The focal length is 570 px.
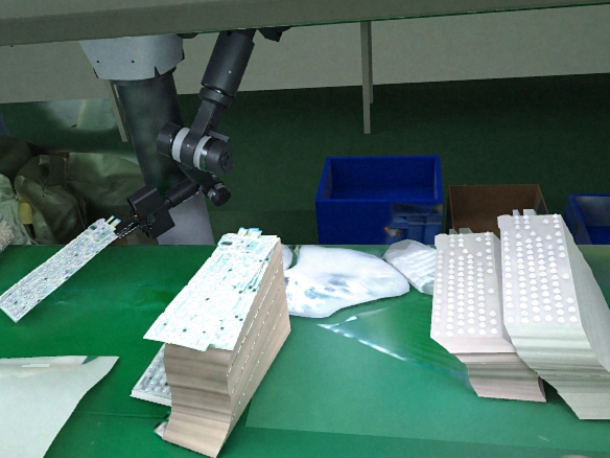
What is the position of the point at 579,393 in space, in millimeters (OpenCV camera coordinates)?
(492, 296, 1035)

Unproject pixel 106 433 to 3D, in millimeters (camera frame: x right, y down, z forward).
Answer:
(-398, 409, 1114)

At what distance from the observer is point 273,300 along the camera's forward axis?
1.215m

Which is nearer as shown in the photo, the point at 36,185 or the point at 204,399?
the point at 204,399

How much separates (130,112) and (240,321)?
32.03 inches

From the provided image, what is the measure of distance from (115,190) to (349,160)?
1059mm

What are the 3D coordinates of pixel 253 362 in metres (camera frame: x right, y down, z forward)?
(-0.103, 0.264, 1.117)

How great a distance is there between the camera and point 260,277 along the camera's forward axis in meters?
1.115

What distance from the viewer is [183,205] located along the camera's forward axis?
1.707 meters

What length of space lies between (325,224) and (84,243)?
42.86 inches

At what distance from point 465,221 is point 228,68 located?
5.622 feet

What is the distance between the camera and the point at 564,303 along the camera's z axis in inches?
40.21

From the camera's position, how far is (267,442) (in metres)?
1.066

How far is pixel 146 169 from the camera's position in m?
1.648

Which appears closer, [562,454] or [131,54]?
[562,454]

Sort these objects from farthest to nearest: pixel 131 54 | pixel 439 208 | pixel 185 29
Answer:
pixel 439 208 > pixel 131 54 > pixel 185 29

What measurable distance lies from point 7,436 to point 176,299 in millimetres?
408

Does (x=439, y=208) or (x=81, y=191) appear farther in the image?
(x=81, y=191)

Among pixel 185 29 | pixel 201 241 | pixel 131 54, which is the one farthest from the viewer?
pixel 201 241

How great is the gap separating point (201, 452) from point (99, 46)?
100.6 cm

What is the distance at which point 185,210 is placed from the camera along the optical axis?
1719mm

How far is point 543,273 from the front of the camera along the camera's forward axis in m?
1.089

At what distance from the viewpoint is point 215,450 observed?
1041mm
